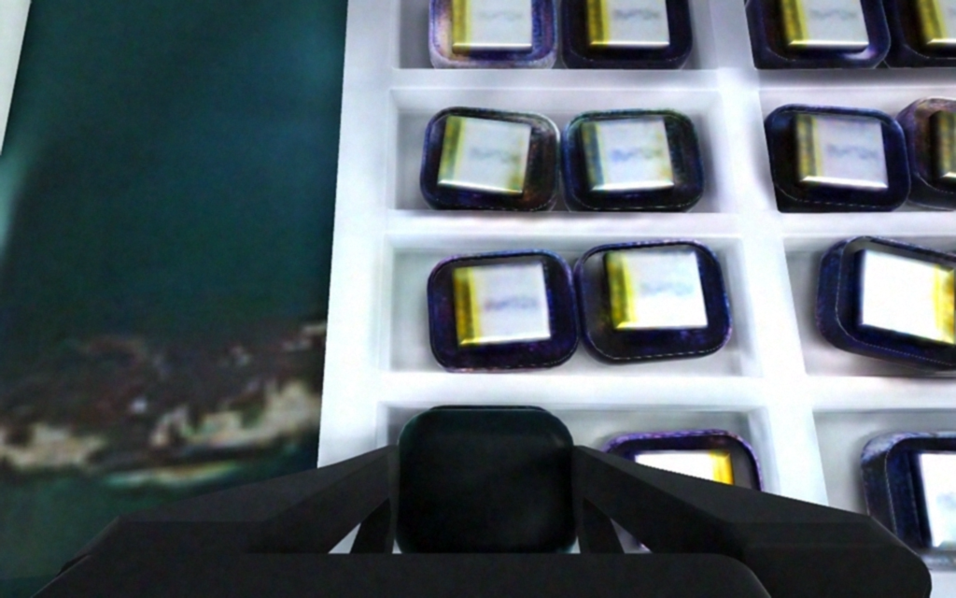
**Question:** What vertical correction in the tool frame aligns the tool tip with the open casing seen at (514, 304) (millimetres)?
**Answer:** up 34 mm

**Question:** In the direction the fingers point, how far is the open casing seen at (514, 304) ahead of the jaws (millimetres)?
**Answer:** roughly 38 mm

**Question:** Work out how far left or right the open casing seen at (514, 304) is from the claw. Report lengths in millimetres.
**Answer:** right 10 mm

